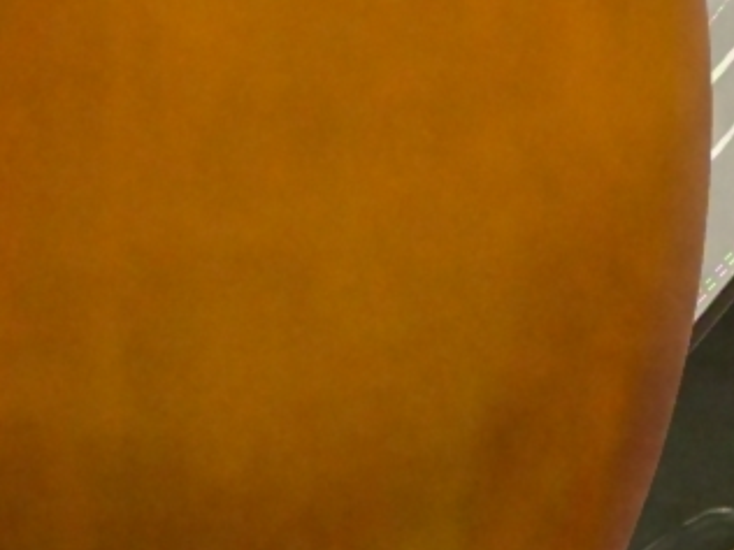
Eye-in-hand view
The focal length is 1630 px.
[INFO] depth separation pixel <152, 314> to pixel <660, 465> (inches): 6.0
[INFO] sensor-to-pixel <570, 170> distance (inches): 3.3
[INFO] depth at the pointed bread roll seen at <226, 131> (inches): 2.9
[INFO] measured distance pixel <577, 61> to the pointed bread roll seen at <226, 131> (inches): 0.8
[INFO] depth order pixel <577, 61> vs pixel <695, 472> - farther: pixel <695, 472>
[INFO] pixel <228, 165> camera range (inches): 3.0
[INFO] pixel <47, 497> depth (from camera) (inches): 3.3
